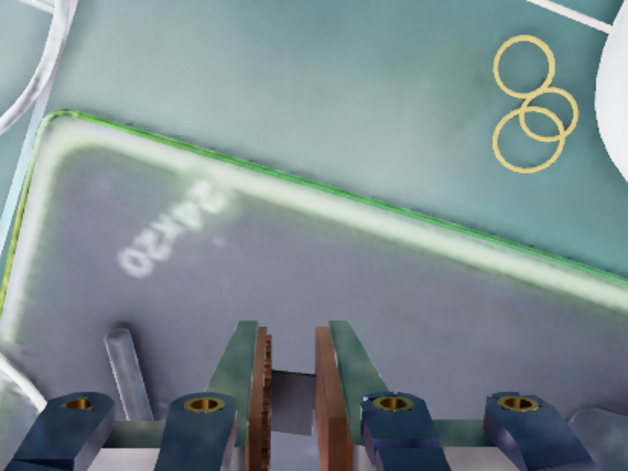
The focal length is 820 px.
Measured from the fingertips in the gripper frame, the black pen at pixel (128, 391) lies 0.054 m left, 0.038 m down and 0.090 m forward.
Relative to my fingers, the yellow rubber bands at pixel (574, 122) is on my right.
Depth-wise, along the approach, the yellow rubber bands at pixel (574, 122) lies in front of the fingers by 0.081 m.
